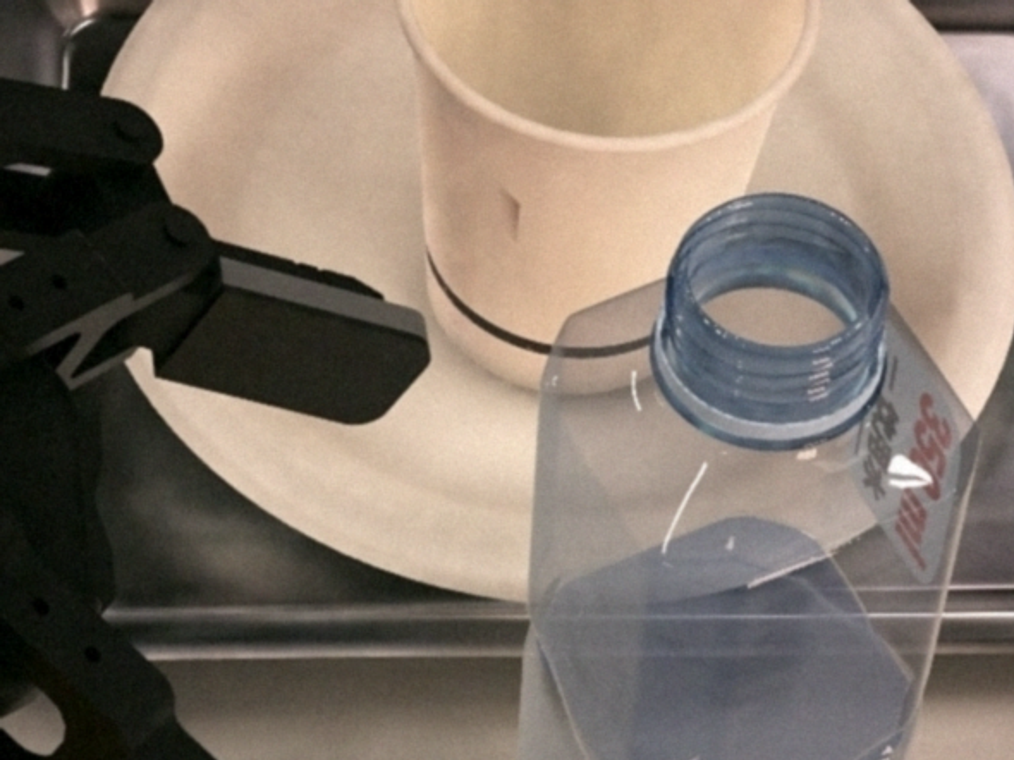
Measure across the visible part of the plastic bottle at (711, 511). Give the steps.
True span ≈ 6.4 cm
Edges: (533, 501), (962, 527)
Apparent span = √((962 − 533)² + (527 − 501)²) = 430 px
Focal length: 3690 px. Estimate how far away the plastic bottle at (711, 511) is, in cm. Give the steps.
Distance = focal length × true span / apparent span = 3690 × 6.4 / 430 = 54.9 cm
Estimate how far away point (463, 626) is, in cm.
64.5
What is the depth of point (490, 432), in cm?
68.8
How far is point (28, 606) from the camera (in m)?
0.474
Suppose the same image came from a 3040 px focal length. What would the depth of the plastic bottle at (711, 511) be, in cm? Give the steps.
Distance = focal length × true span / apparent span = 3040 × 6.4 / 430 = 45.2 cm
